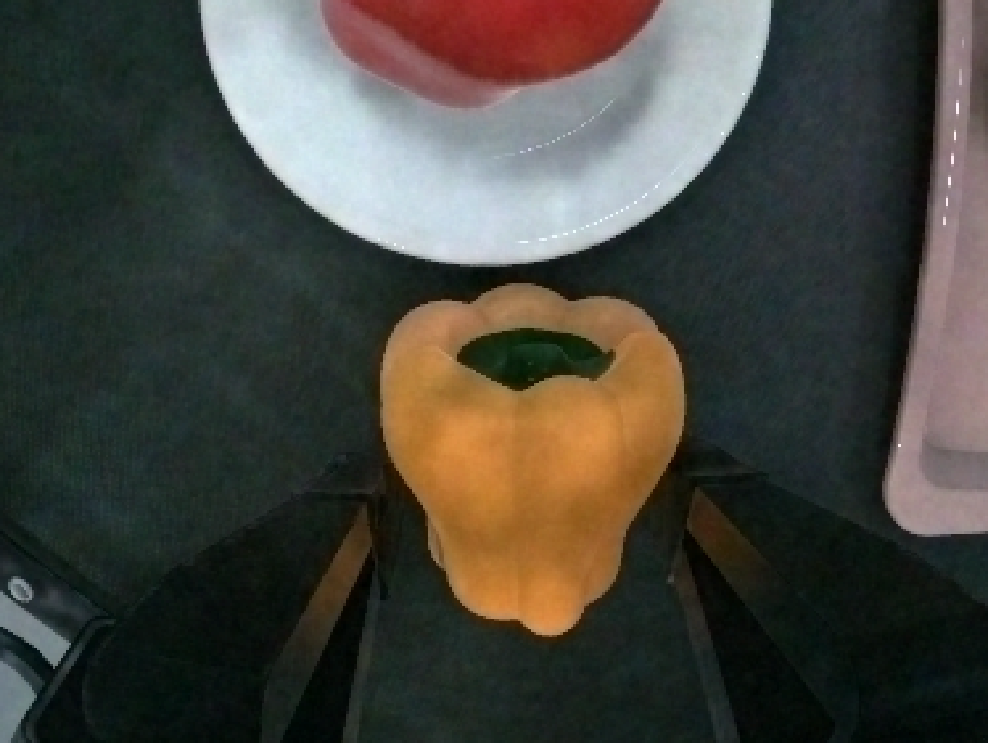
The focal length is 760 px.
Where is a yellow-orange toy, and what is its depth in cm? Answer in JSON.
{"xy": [579, 450], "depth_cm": 9.8}
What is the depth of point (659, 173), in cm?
12.7
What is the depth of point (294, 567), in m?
0.09
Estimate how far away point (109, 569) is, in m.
0.16
